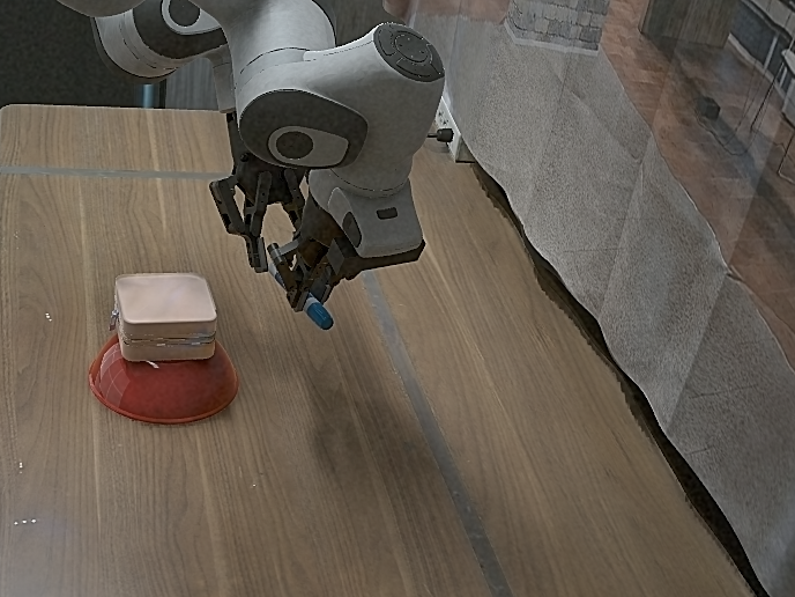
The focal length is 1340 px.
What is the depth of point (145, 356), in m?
1.40
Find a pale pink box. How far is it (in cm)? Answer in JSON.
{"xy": [183, 319], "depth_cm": 138.6}
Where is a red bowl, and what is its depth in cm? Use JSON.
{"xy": [210, 387], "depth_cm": 142.4}
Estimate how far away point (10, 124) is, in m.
1.94
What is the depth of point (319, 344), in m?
1.56
